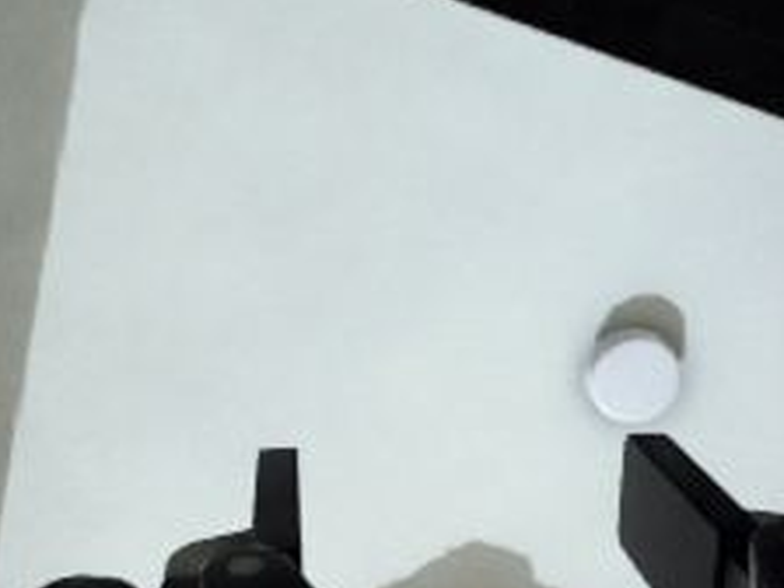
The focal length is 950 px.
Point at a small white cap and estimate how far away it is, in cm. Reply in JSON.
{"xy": [649, 365], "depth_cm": 30.5}
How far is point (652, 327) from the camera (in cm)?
31.0
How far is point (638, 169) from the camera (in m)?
0.295
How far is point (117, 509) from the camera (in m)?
0.335
